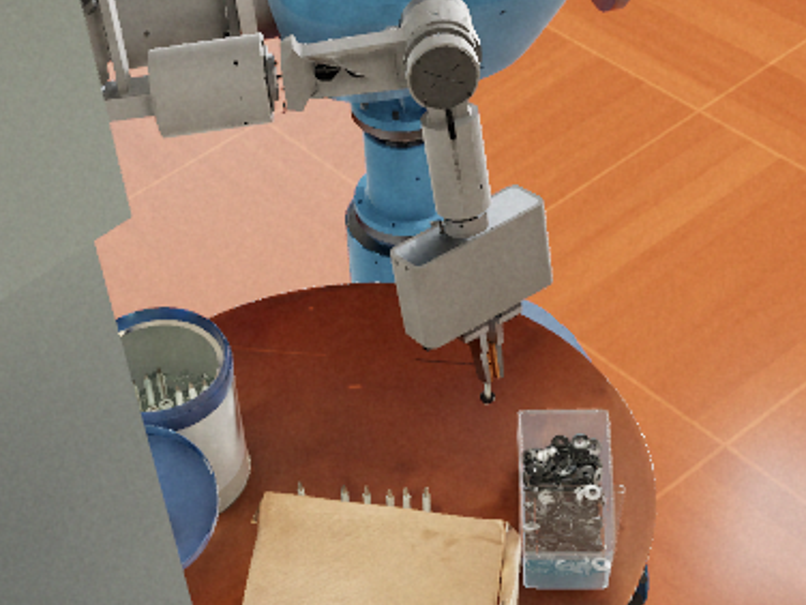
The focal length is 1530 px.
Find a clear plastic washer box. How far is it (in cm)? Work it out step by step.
Position in the image: (584, 528)
Edge pixels: (519, 499), (623, 497)
Size in the image = sqrt((623 - 519)^2 + (499 - 497)^2) = 104 px
Actual size: about 7.6 cm
Depth = focal length * actual size / size in the image = 1530 * 7.6 / 104 = 111.8 cm
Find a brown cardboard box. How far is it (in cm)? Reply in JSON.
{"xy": [395, 586], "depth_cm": 123.3}
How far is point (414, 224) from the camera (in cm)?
181.0
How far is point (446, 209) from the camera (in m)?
1.268
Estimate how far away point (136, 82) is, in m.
1.266
